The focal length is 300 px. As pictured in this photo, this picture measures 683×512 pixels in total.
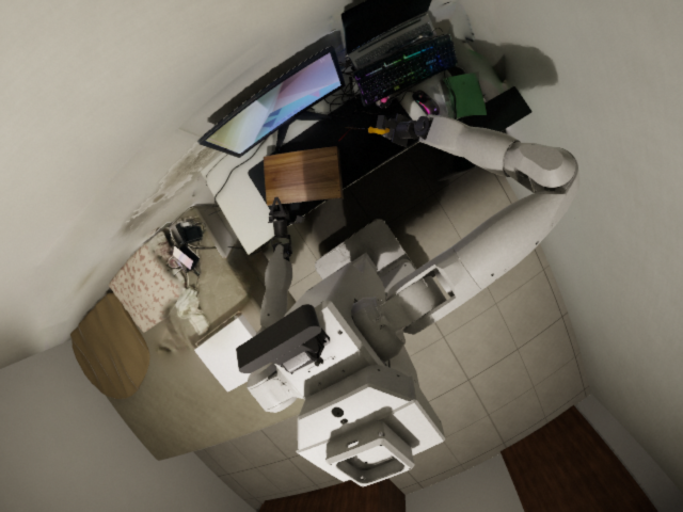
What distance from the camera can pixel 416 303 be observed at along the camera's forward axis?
60.1 centimetres

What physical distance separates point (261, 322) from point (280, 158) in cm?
66.1

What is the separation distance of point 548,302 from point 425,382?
1.12 m

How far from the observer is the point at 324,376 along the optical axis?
22.76 inches

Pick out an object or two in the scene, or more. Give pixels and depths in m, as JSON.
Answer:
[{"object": "black lit keyboard", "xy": [375, 82], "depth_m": 1.024}, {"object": "laptop", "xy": [355, 30], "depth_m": 0.831}, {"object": "brown wooden box", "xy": [292, 178], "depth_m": 1.173}, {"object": "computer monitor", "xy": [290, 97], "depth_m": 0.960}, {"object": "green rectangular sheet", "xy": [471, 99], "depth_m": 1.100}, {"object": "pale cloth", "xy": [199, 318], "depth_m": 1.621}]

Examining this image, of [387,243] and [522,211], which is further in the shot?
[387,243]

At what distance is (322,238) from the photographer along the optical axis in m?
2.03

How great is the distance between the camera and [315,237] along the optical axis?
203.4 centimetres

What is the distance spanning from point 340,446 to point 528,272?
77.06 inches

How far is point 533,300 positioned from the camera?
190.5 cm

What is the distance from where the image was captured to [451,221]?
190.5 centimetres

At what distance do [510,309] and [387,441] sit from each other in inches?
74.07

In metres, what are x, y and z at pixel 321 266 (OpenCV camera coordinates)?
(-0.118, 0.060, 1.798)

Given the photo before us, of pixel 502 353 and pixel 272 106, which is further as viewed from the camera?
pixel 502 353

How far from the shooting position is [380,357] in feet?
2.03

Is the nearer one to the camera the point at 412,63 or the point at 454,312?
the point at 412,63

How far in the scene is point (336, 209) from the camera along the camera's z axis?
1988 mm

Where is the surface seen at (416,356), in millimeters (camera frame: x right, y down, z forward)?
(549, 736, 2076)
